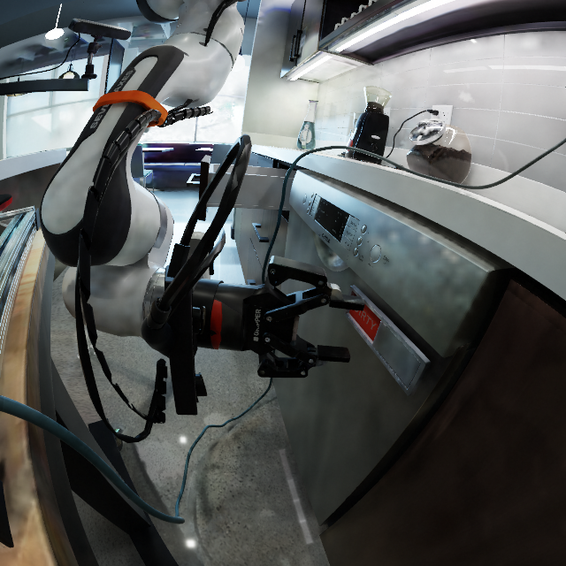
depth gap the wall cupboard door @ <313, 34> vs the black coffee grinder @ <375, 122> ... 175mm.
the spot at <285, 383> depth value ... 802mm.
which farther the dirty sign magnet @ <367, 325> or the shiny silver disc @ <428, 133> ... The shiny silver disc.
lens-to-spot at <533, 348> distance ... 157mm.
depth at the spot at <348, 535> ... 402mm.
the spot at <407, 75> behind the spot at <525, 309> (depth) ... 821mm.
